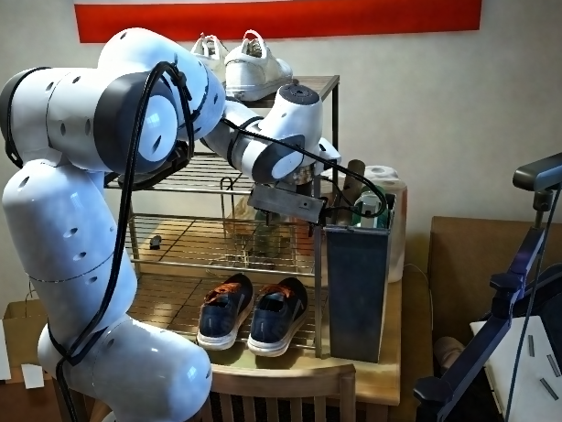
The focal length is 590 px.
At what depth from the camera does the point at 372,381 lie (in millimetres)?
1359

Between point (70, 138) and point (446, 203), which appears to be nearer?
point (70, 138)

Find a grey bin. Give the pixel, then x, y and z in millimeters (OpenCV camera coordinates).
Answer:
(371,256), at (196, 99, 1297)

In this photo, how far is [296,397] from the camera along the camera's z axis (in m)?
1.27

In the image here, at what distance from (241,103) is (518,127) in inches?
47.75

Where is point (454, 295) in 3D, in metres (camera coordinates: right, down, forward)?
(0.540, 0.262, 1.872)

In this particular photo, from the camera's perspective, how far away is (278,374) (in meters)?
1.22

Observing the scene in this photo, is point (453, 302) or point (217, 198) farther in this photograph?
point (217, 198)

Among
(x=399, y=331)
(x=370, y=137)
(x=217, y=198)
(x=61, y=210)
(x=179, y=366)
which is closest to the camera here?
(x=61, y=210)

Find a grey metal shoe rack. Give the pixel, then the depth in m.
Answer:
(317, 249), 1.326 m

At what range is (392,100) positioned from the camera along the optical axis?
1944 mm

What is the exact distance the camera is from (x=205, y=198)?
220.6cm

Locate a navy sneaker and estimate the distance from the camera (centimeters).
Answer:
[289, 298], 146.2 centimeters

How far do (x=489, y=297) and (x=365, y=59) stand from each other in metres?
0.84

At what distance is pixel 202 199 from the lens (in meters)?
2.21

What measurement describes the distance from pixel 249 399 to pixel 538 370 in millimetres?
882

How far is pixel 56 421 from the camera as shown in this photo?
2.28m

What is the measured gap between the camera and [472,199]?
6.636 feet

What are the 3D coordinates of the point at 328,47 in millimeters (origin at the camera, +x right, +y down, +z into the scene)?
(152, -531, 1915)

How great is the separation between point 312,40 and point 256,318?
0.98 metres
